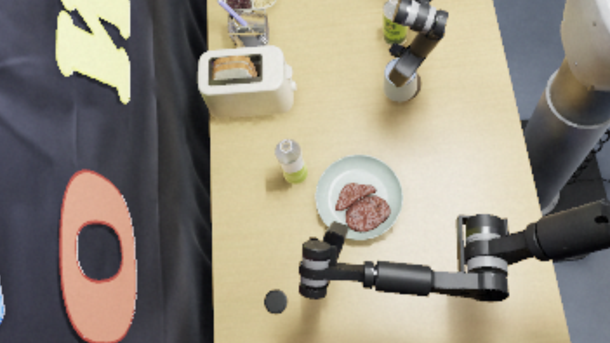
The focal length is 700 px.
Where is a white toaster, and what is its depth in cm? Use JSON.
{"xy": [275, 75], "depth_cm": 177.4}
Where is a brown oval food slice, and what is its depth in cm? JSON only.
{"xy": [358, 213], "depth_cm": 174.8}
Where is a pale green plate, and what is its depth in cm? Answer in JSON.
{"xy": [388, 178], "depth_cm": 178.1}
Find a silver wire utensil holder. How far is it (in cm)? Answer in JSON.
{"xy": [240, 39], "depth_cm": 202.6}
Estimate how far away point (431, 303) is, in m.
1.650
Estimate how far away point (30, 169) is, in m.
1.129
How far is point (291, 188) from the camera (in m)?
1.818
